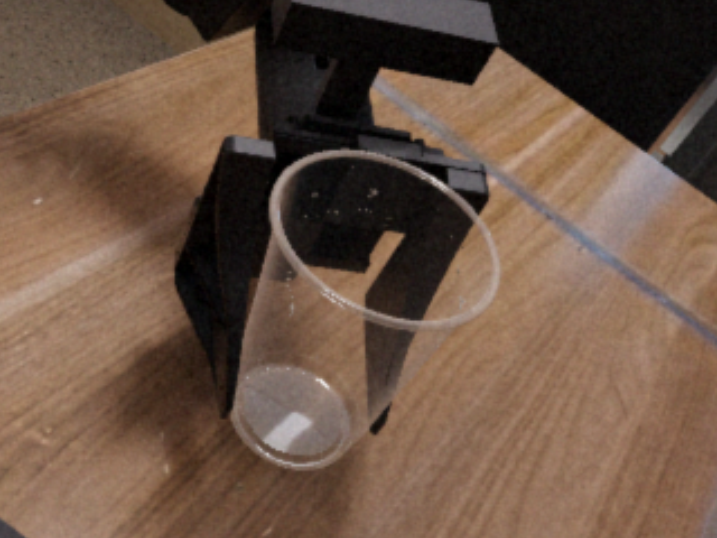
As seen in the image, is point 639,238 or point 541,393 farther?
point 639,238

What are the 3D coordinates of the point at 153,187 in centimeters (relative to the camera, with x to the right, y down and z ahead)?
(-12.2, -4.9, 62.0)

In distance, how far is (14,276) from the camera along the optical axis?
515 mm

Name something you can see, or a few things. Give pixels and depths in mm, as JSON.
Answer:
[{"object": "clear container", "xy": [379, 220], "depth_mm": 460}]

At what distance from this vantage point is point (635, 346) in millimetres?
743

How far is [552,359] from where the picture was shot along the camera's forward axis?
0.68 metres

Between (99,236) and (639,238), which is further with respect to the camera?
(639,238)

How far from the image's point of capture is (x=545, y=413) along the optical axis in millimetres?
639

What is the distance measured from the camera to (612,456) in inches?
25.20

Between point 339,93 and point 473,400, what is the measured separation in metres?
0.22

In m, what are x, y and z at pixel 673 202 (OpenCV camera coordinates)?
(0.272, -0.058, 0.947)

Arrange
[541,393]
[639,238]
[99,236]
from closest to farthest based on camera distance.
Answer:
1. [99,236]
2. [541,393]
3. [639,238]

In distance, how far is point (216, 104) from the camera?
72.0cm

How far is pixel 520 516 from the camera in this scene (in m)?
0.56

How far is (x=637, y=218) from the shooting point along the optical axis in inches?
35.10

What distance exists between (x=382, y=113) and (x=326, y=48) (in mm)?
388

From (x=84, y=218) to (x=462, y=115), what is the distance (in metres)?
0.41

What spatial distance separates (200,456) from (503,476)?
6.99 inches
